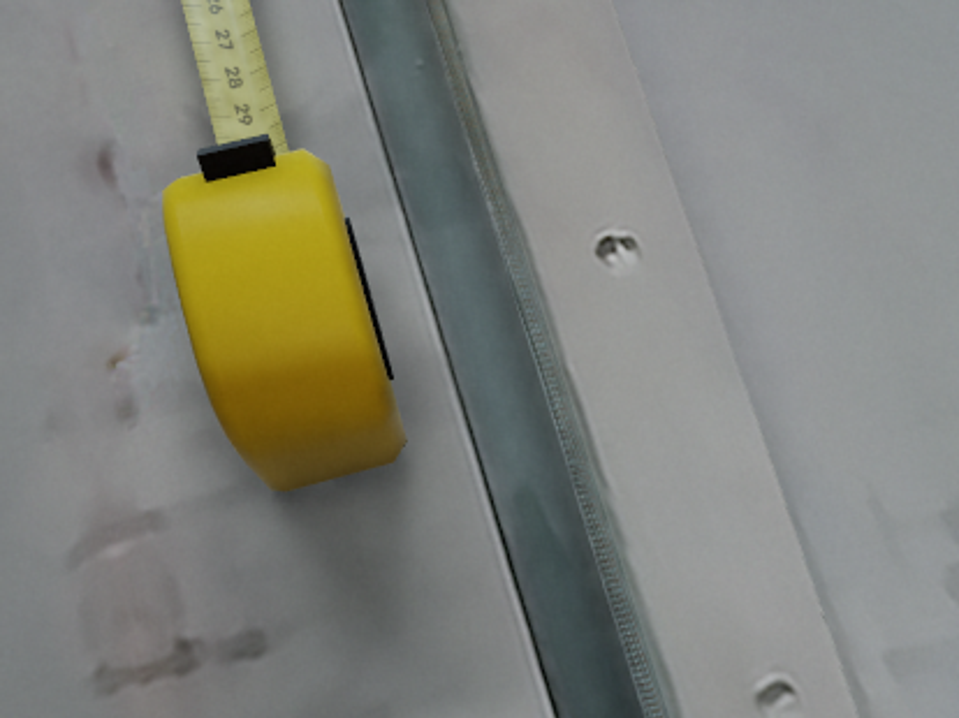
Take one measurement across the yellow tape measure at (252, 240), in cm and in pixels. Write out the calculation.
True size ≈ 3.3 cm
Endpoints: (171, 263), (347, 215)
Apparent size = sqrt((347 - 171)^2 + (263 - 215)^2) = 182 px
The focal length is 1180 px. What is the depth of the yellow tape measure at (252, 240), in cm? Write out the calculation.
Distance from the camera = focal length * true size / apparent size = 1180 * 3.3 / 182 = 21.4 cm
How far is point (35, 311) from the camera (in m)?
0.265
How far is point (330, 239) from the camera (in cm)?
21.5
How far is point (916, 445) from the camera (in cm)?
29.1
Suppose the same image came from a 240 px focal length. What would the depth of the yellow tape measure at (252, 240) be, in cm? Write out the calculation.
Distance from the camera = focal length * true size / apparent size = 240 * 3.3 / 182 = 4.4 cm
